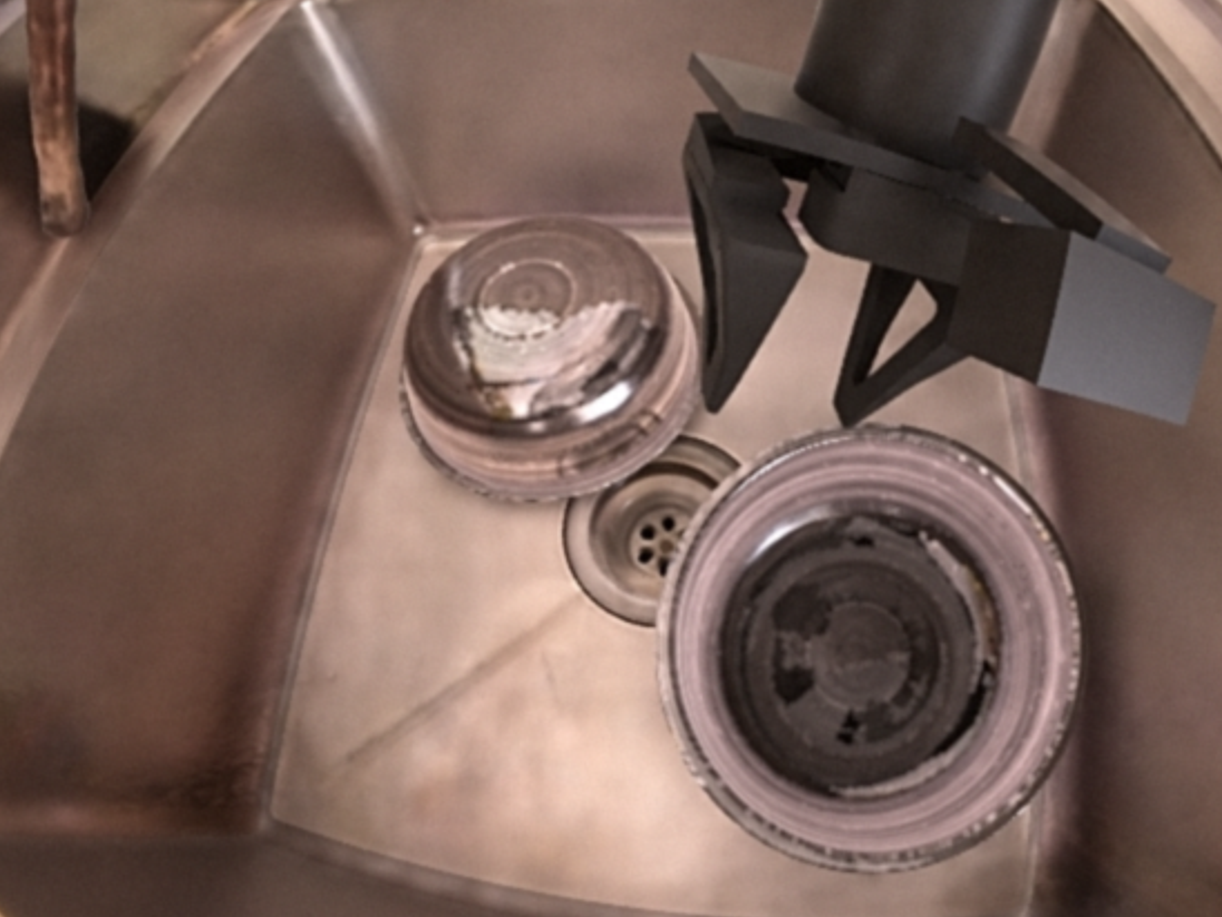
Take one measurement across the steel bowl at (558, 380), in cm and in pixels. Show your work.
Actual size ≈ 17.6 cm
Edges: (550, 216), (550, 502)
Size in the image = 502 - 216 = 286 px
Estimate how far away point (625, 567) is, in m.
0.397
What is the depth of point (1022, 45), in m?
0.102
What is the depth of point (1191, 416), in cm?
18.5
